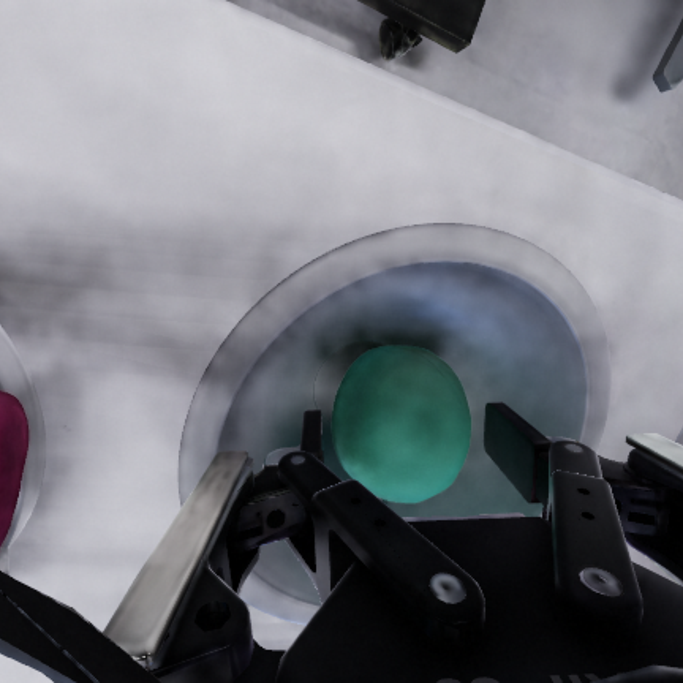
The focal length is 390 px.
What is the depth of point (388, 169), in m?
0.106
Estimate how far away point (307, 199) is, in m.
0.103
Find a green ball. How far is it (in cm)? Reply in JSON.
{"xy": [426, 441], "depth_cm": 13.6}
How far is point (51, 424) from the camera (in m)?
0.107
